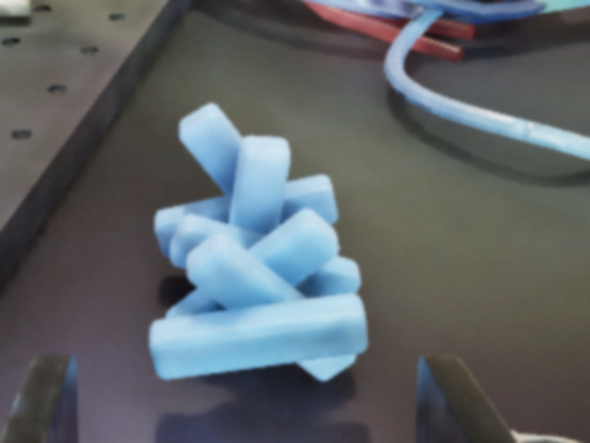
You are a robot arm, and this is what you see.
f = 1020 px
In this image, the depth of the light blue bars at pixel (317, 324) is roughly 19 cm.
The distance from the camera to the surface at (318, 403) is 21 cm.
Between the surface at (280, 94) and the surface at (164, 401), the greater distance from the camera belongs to the surface at (280, 94).
